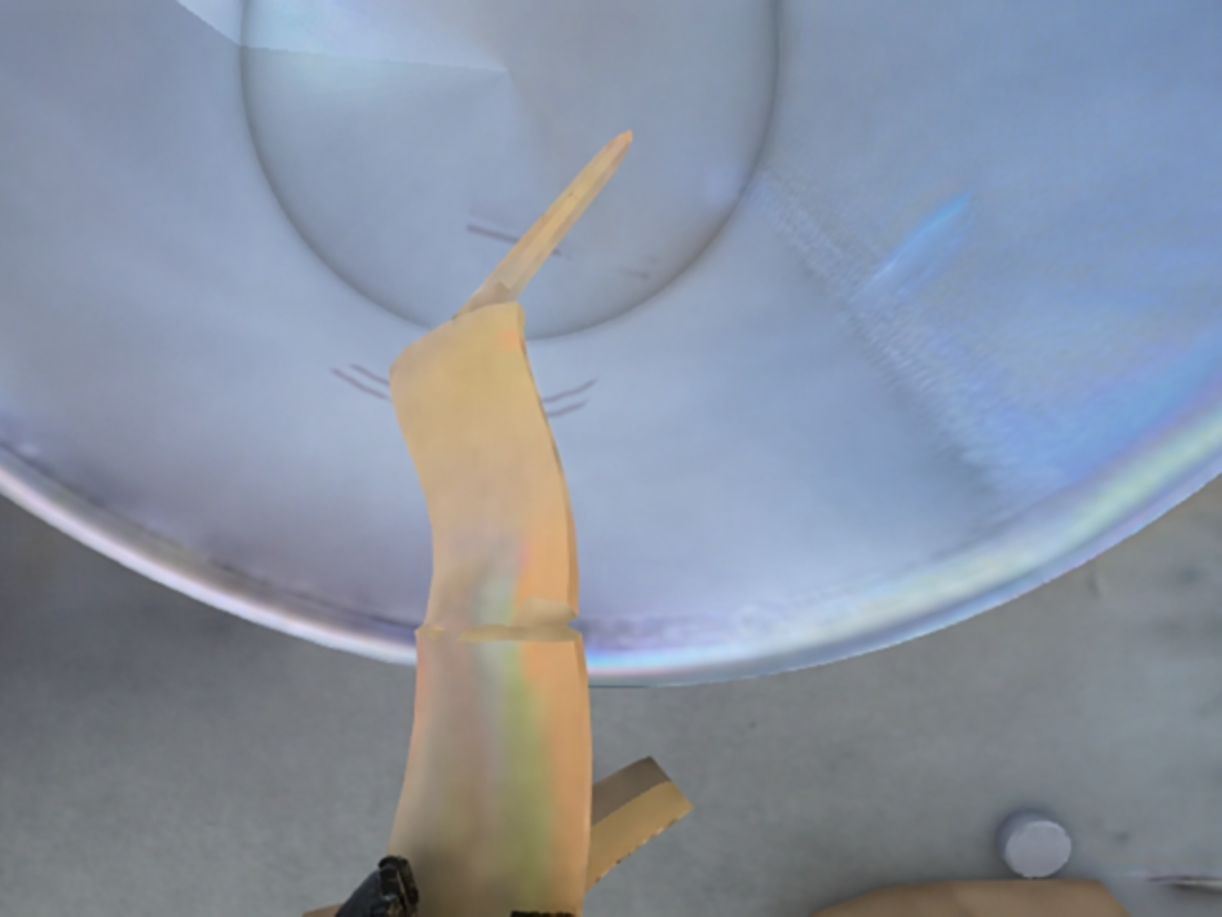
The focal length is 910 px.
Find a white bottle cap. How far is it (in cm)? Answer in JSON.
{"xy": [1028, 830], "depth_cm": 52.8}
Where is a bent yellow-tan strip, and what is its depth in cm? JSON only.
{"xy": [482, 763], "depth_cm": 7.6}
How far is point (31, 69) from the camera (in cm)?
24.9
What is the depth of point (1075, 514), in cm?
14.2
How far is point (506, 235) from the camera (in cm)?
46.4
